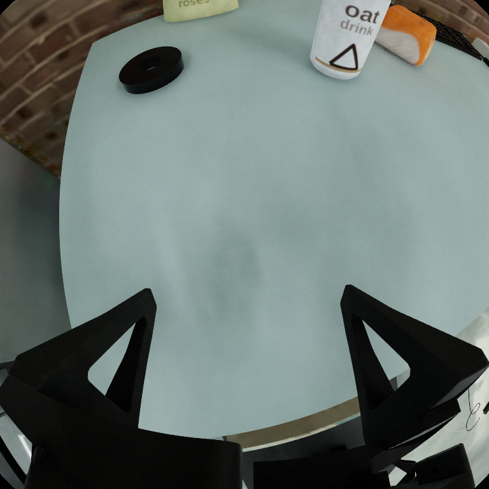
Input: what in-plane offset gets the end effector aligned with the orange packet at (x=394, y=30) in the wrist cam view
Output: 22.8 cm to the right and 26.5 cm up
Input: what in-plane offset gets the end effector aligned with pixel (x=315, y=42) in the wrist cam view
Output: 7.6 cm to the right and 18.2 cm up
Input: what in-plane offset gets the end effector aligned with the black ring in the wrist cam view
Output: 11.8 cm to the left and 14.0 cm up
